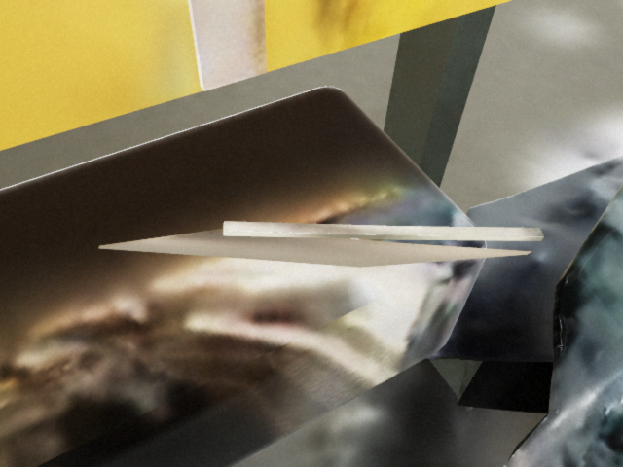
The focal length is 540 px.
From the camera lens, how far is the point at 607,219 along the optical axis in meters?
0.428

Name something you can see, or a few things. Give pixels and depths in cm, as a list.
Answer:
- thin greyish slab [292, 248]: 24.6 cm

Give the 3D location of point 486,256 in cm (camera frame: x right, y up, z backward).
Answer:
(7.9, -1.0, -24.4)

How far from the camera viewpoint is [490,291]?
58.8 cm

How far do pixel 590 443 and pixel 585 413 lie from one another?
0.075 feet

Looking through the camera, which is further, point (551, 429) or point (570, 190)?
point (570, 190)

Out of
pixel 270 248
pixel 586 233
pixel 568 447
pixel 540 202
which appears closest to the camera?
pixel 270 248

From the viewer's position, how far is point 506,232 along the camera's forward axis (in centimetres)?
21.7

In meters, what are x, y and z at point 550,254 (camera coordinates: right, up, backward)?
(0.270, -0.024, -0.611)

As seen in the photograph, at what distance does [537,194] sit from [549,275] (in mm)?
163

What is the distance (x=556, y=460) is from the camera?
0.402 metres

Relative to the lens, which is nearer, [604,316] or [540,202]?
[604,316]

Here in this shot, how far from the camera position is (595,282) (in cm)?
41.9

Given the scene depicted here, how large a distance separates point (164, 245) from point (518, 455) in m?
0.320

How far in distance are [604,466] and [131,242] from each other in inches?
14.78

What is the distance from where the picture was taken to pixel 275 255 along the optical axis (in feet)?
0.922

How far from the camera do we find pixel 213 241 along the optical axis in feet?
0.749

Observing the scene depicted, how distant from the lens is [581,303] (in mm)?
418
